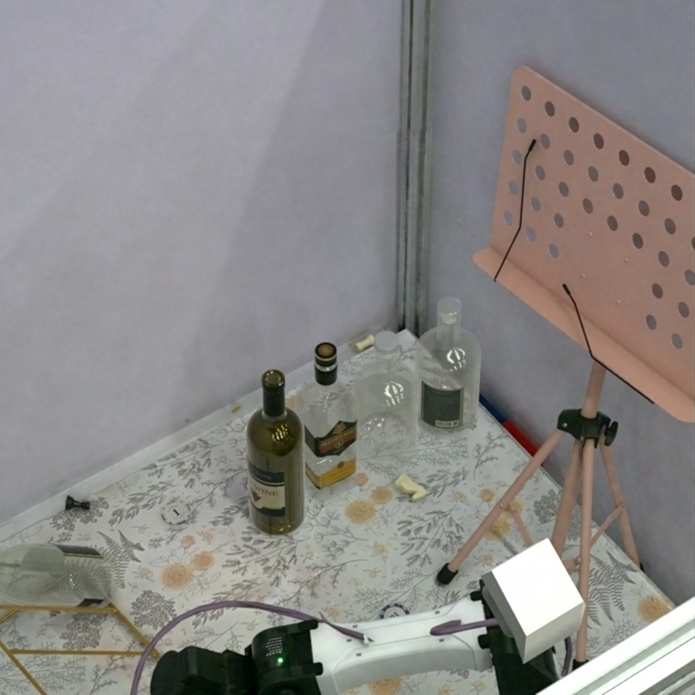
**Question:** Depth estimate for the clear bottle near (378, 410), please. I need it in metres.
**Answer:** 2.58 meters

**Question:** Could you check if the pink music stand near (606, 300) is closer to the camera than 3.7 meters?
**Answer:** yes

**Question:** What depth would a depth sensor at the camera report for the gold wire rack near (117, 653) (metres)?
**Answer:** 2.42 meters

